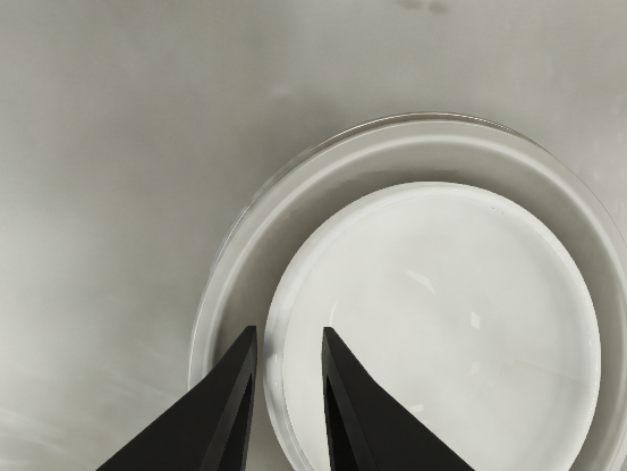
The distance between the lens and point (53, 467) is 14.8 centimetres.
The distance between the camera and point (316, 53) comes out to 15.3 centimetres.
Of point (517, 78) and point (545, 160), the one sitting further away is point (517, 78).
Measured from the camera, point (125, 265) sits behind point (426, 454) by 9.3 centimetres.
Measured from the camera, point (325, 320) is 14.3 centimetres away.
Going straight from point (53, 467) to point (545, 160) covers 26.1 centimetres.
In the real scene, point (325, 320) and point (125, 265) are separated by 10.0 centimetres, point to point.
